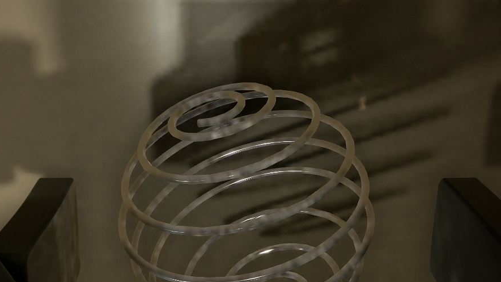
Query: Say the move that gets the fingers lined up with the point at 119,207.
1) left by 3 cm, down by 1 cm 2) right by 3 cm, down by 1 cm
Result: 1
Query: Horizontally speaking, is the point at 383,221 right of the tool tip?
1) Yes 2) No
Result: 1
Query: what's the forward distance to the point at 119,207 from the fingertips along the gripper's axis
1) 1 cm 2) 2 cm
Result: 2
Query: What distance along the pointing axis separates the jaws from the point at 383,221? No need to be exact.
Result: 2 cm
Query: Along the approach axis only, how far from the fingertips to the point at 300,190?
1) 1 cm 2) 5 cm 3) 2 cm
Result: 3
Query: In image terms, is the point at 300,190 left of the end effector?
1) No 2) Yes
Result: 1
